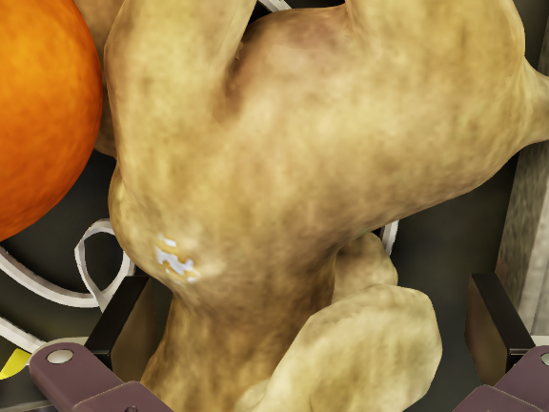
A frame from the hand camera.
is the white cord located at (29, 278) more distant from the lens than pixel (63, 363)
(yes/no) yes
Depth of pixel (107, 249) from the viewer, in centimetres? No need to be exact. approx. 22 cm
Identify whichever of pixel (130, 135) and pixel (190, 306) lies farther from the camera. pixel (190, 306)
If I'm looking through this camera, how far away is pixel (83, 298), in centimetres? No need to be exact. approx. 22 cm
